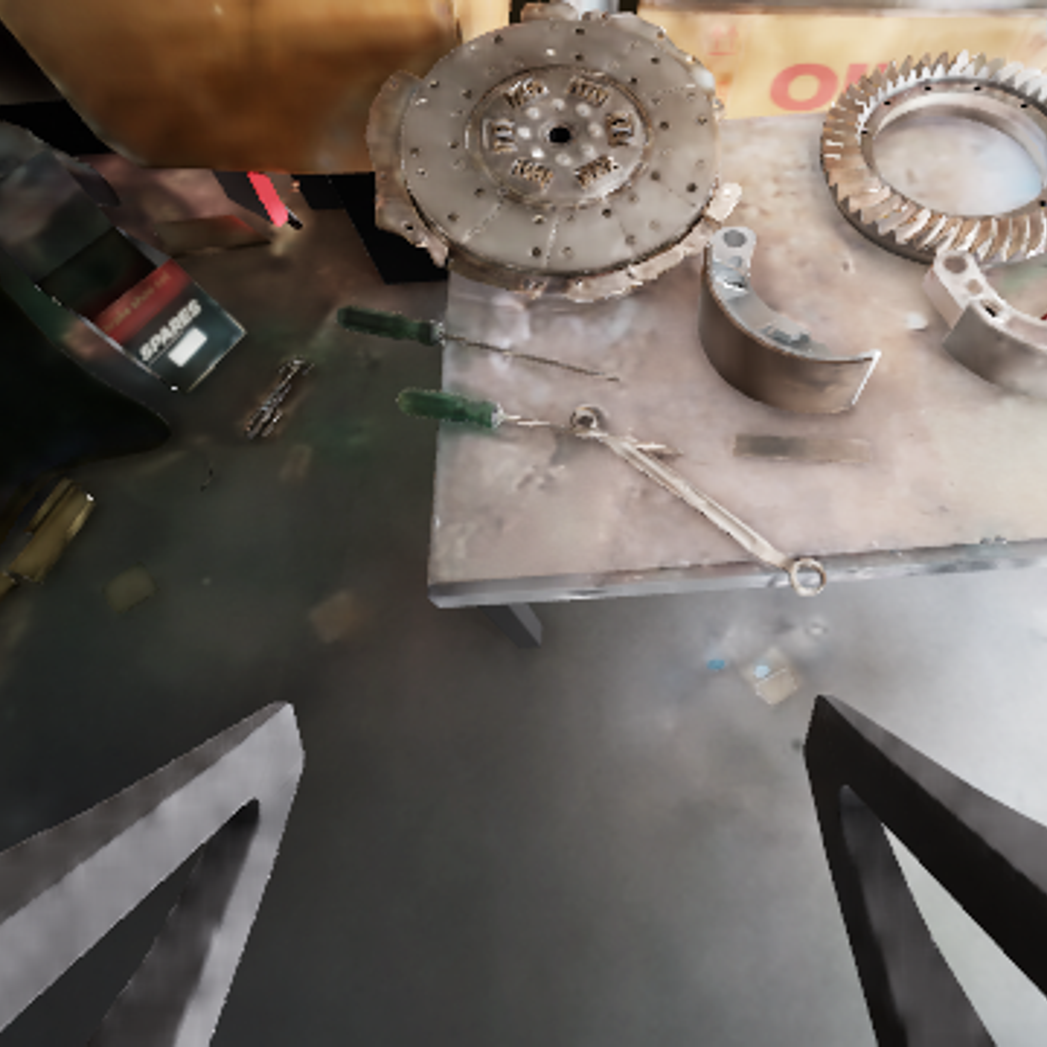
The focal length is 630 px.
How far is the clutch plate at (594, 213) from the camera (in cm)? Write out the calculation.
True span ≈ 30.4 cm
Edge pixels: (401, 148), (720, 148)
Span in pixels = 720 - 401 = 319 px
Depth = focal length * true span / span in pixels = 630 * 30.4 / 319 = 60.0 cm
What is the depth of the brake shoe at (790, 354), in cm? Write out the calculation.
True span ≈ 17.8 cm
Edge pixels: (701, 269), (847, 409)
Span in pixels = sqrt((847 - 701)^2 + (409 - 269)^2) = 202 px
Depth = focal length * true span / span in pixels = 630 * 17.8 / 202 = 55.5 cm
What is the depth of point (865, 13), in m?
0.81
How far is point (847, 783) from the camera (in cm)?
9.6
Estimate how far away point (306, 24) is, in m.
0.68
